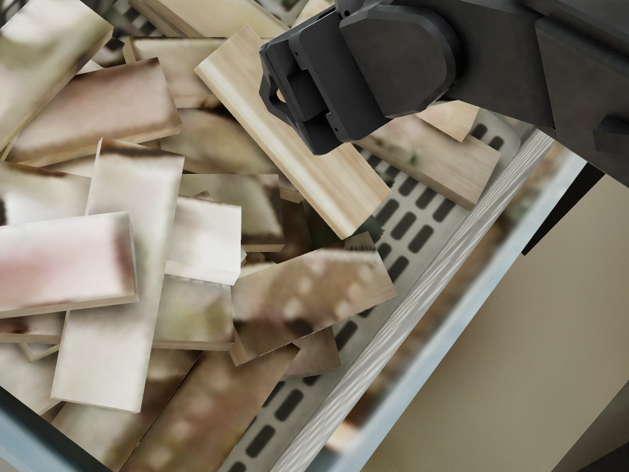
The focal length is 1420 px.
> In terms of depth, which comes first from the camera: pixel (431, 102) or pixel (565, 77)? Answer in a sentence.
Weighing pixel (431, 102) against pixel (565, 77) for camera distance, the nearer is pixel (565, 77).
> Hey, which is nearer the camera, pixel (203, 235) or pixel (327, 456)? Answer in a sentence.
Of pixel (203, 235) and pixel (327, 456), nearest the camera position is pixel (327, 456).
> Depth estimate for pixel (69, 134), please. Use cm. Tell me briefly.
The z-distance from the camera to pixel (69, 134) is 86.0 centimetres.
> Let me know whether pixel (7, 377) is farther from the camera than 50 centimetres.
Yes.
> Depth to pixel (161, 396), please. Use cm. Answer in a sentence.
The distance from the camera to pixel (161, 396) comes out to 84.8 centimetres.
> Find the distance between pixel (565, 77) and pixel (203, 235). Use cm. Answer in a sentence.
Measured point to point, pixel (565, 77) and pixel (203, 235) are 30.0 centimetres apart.
